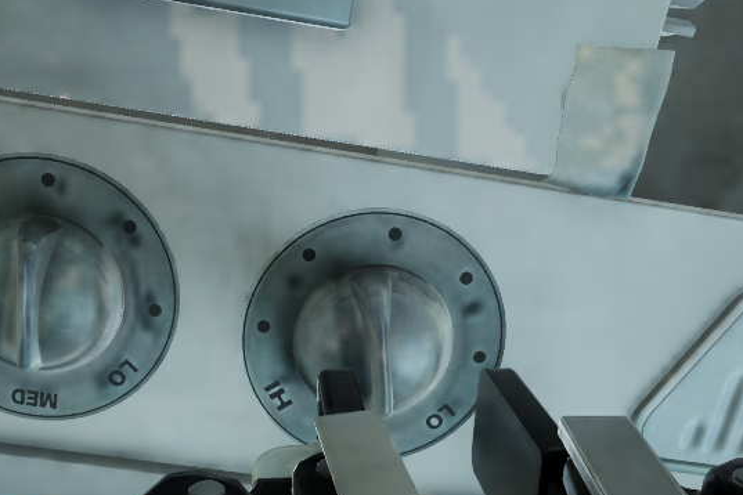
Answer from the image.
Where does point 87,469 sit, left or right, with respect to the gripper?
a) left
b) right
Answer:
a
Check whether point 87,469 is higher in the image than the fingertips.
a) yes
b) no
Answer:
b
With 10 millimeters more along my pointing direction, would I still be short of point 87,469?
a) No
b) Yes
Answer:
b
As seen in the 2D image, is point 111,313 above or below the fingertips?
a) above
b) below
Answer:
a
